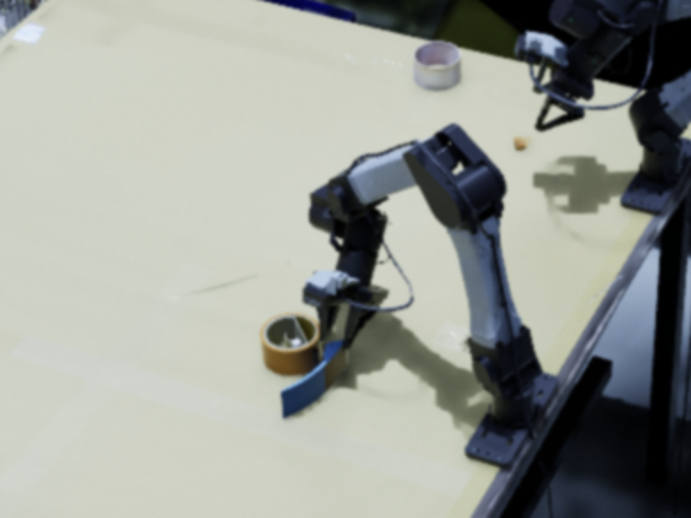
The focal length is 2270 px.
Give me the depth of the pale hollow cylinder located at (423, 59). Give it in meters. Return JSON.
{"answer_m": 3.98}
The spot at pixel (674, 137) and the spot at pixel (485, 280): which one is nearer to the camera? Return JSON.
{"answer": "spot at pixel (485, 280)"}
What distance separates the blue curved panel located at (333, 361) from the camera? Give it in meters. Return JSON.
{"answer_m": 3.35}
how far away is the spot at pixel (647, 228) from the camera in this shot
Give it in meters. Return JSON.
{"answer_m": 3.63}
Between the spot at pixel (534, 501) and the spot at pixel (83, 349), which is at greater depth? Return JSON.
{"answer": "spot at pixel (534, 501)"}
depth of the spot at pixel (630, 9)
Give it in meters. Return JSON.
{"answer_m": 3.47}
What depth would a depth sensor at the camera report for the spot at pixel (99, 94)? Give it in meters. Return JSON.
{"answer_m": 3.97}
